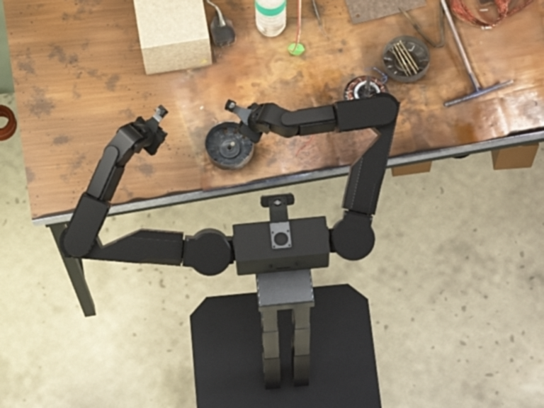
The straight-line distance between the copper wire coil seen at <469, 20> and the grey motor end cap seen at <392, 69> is 28 cm.
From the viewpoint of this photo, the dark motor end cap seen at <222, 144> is 456 cm away.
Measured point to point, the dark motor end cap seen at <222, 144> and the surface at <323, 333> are 95 cm apart.
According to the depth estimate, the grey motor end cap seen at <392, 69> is 465 cm from the camera.
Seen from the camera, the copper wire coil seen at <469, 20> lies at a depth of 470 cm.
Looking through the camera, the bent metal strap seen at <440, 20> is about 471 cm away.
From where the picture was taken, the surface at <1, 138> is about 573 cm away.
